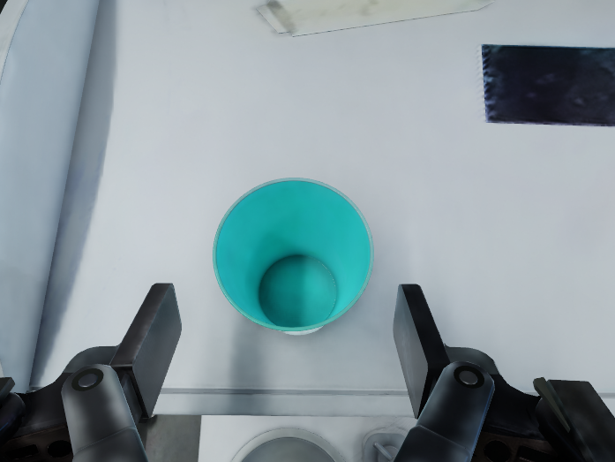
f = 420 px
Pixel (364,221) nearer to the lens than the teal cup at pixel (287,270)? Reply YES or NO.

YES

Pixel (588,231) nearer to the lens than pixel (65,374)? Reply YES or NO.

NO

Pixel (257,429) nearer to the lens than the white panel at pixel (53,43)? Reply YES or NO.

NO

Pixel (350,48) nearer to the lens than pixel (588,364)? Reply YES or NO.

NO

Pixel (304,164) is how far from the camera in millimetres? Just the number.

214

